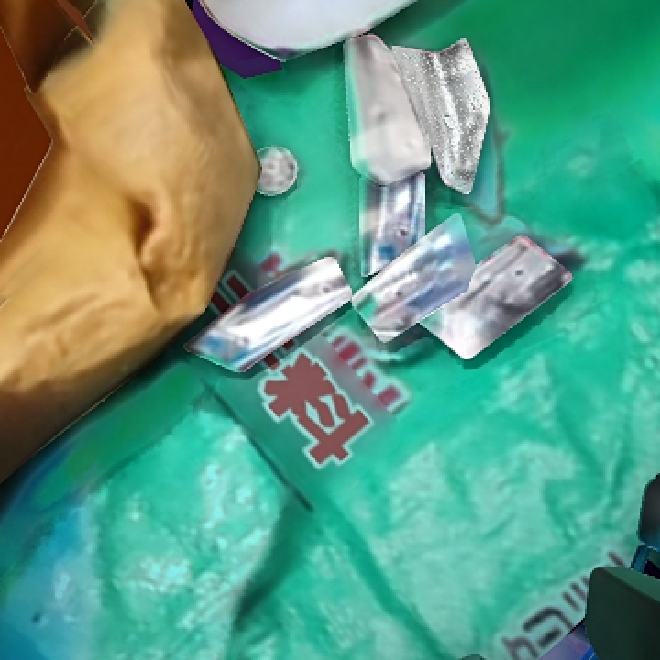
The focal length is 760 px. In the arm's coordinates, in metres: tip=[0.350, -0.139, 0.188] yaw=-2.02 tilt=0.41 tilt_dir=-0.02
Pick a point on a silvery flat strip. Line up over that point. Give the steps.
Silvery flat strip: at (257, 312)
Going straight down, the gripper lands at: (329, 531)
Error right in the image ≈ -0.023 m
Error up in the image ≈ 0.075 m
Image right, in the arm's axes = (cos(yaw), sin(yaw)) = (cos(-2.02), sin(-2.02)) = (-0.434, -0.901)
Image up, in the arm's axes = (-sin(yaw), cos(yaw)) = (0.901, -0.434)
Move = error right × image right + error up × image up = -0.023 × (-0.434, -0.901) + 0.075 × (0.901, -0.434) = (0.078, -0.012) m
Target = tip + move = (0.350, -0.139) + (0.078, -0.012) = (0.428, -0.151) m
Distance to move = √(0.078² + (-0.012)²) = 0.079 m
Lined up already (within 0.02 m)? 0.079 ≥ 0.02, so no
